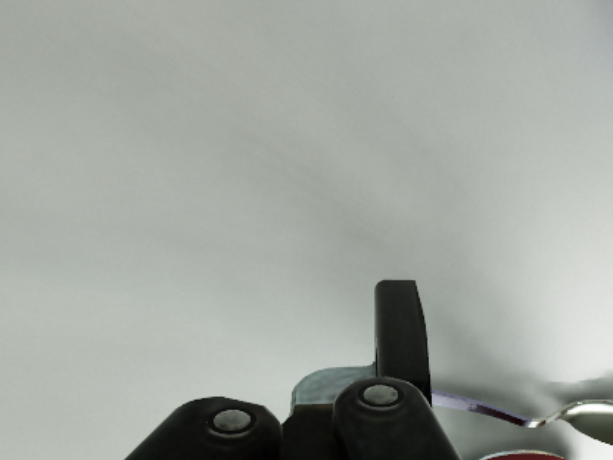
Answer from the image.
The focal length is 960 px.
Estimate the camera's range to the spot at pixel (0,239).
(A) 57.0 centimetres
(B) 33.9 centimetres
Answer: B
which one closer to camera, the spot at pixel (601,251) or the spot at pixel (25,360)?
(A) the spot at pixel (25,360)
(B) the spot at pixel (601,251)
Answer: B
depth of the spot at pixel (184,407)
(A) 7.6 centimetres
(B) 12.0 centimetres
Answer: B
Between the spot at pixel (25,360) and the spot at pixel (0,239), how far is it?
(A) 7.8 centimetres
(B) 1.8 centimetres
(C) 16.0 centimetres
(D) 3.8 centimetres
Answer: A
